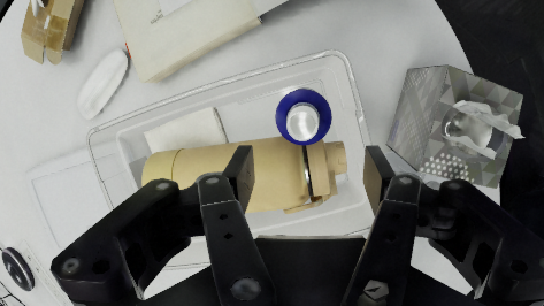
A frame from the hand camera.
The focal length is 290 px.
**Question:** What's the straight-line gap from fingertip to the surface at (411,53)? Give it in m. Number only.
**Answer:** 0.300

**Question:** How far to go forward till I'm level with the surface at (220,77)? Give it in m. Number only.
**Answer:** 0.251

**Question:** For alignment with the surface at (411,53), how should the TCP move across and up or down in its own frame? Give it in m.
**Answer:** right: 0.149, up: 0.041

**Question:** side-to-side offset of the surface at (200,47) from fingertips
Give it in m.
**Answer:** left: 0.136

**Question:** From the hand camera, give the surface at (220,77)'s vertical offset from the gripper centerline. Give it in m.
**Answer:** up: 0.006

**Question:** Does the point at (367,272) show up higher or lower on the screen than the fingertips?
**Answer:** lower

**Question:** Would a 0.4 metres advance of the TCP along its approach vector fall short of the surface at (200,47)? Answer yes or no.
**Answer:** no

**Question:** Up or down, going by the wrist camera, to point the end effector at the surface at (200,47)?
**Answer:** up

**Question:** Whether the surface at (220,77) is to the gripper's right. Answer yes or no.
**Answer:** no

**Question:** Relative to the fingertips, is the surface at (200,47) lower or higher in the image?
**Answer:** higher

